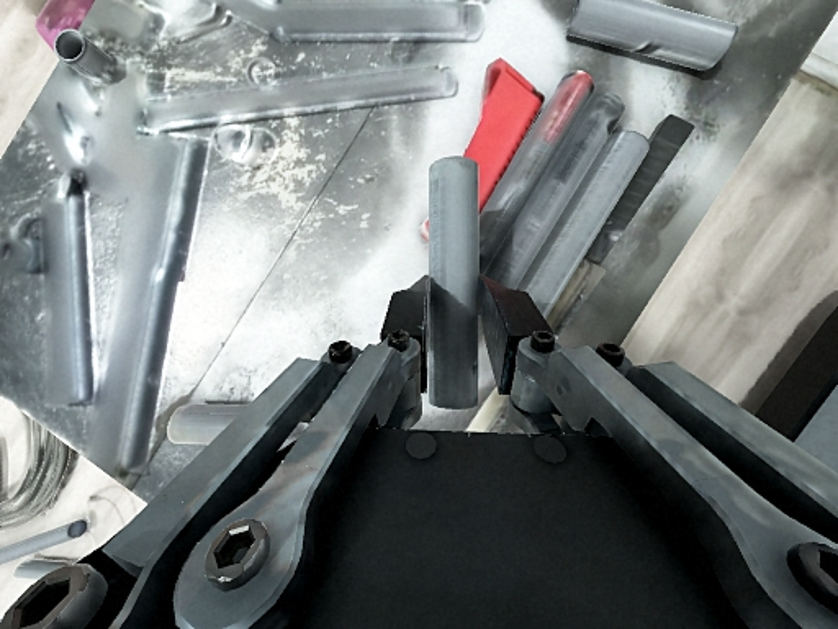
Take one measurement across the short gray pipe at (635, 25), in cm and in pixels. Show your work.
Real size ≈ 9.3 cm
Opposite edges: (572, 8), (726, 49)
Size in pixels = √((726 - 572)² + (49 - 8)²) = 159 px
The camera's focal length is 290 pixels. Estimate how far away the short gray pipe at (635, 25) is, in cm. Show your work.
Depth = focal length · real size / size in pixels = 290 · 9.3 / 159 = 17.0 cm
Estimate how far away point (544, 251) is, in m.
0.177
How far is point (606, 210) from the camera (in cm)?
17.1
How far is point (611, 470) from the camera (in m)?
0.041
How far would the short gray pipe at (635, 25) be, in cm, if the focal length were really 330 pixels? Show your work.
Depth = focal length · real size / size in pixels = 330 · 9.3 / 159 = 19.3 cm
